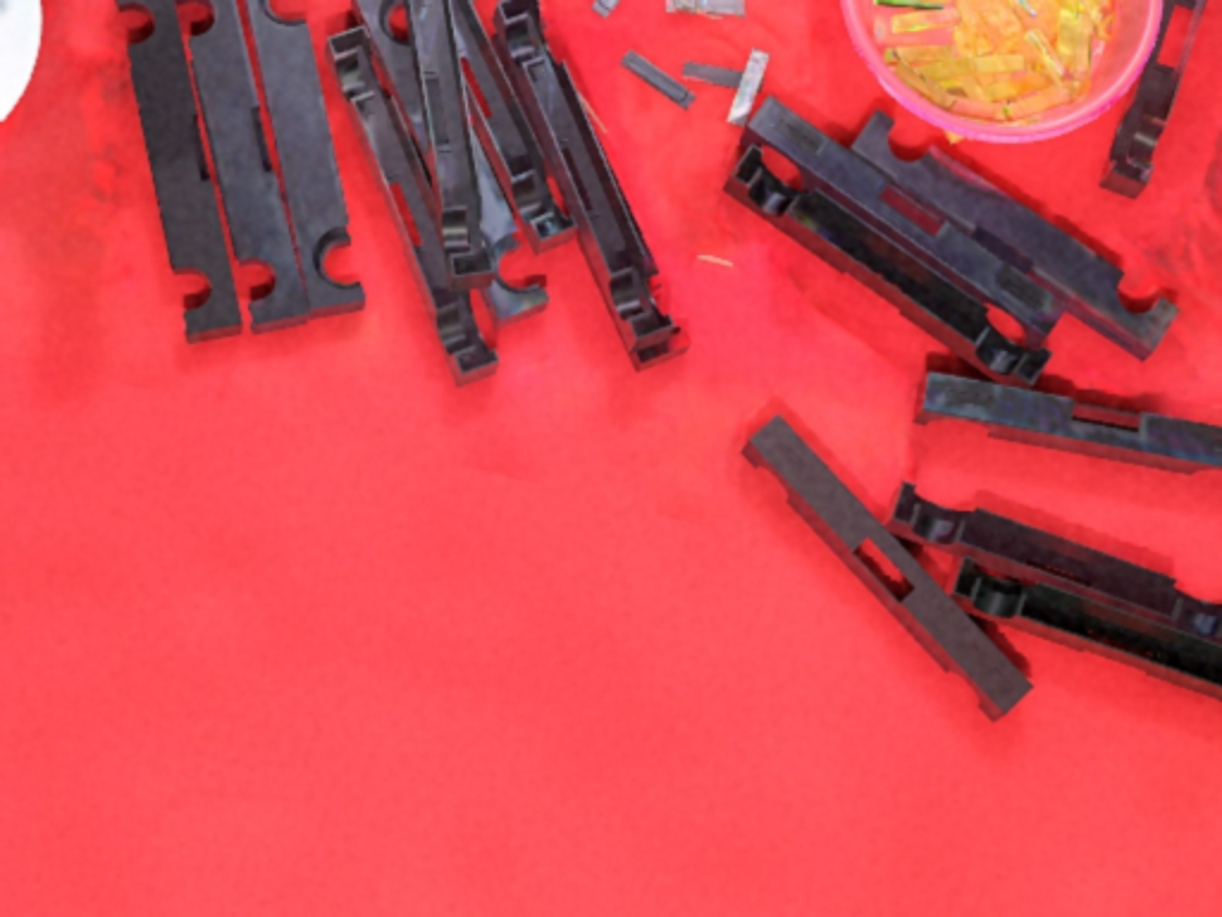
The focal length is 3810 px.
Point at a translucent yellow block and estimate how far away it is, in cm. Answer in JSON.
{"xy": [967, 22], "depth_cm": 203.1}
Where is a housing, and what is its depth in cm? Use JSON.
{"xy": [807, 485], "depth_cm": 195.3}
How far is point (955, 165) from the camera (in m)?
2.009
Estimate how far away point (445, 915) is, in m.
1.913
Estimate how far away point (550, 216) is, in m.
1.968
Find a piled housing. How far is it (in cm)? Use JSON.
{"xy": [385, 156], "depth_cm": 199.3}
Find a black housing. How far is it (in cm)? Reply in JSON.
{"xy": [239, 115], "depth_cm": 196.7}
